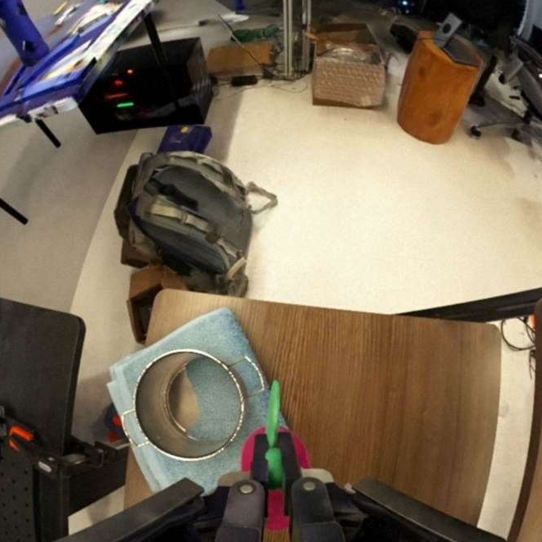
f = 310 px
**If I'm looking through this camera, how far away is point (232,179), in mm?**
about 925 millimeters

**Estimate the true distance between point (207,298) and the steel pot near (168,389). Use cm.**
about 11.5 centimeters

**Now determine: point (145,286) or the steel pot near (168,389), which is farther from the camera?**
point (145,286)

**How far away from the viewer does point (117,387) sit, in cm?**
about 30.6 centimeters

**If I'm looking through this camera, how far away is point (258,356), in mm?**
about 331 millimeters

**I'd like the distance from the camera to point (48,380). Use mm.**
about 293 millimeters

